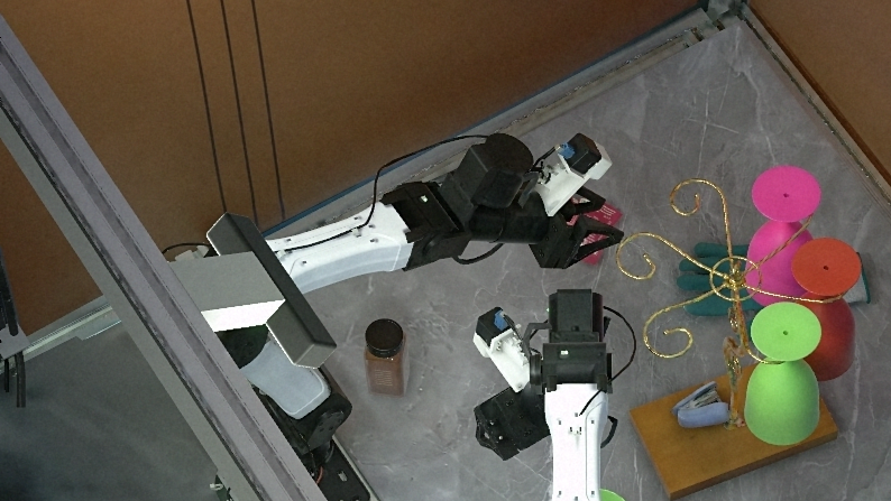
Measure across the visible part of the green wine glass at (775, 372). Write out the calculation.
Actual size ≈ 6.7 cm
Edge pixels: (753, 372), (814, 374)
Size in the image = √((814 - 753)² + (374 - 372)²) = 61 px
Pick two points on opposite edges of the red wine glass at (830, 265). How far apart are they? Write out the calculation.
Actual size ≈ 7.6 cm
Edge pixels: (794, 279), (858, 255)
Size in the image = √((858 - 794)² + (279 - 255)²) = 68 px
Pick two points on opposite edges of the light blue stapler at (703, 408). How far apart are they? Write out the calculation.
Actual size ≈ 5.6 cm
Edge pixels: (678, 422), (721, 400)
Size in the image = √((721 - 678)² + (422 - 400)²) = 48 px
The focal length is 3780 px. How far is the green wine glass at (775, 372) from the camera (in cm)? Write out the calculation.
Depth = focal length · actual size / size in the image = 3780 · 6.7 / 61 = 415.2 cm
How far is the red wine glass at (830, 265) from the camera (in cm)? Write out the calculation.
Depth = focal length · actual size / size in the image = 3780 · 7.6 / 68 = 422.5 cm
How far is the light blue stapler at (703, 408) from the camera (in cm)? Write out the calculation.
Depth = focal length · actual size / size in the image = 3780 · 5.6 / 48 = 441.0 cm
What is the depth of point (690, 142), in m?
4.56
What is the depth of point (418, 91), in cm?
448.4
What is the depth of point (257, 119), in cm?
435.0
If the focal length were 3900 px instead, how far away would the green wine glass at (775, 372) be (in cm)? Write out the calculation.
Depth = focal length · actual size / size in the image = 3900 · 6.7 / 61 = 428.4 cm
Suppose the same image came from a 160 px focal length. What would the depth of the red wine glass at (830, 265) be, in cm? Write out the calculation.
Depth = focal length · actual size / size in the image = 160 · 7.6 / 68 = 17.9 cm
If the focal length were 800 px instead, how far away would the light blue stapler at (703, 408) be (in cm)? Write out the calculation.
Depth = focal length · actual size / size in the image = 800 · 5.6 / 48 = 93.3 cm
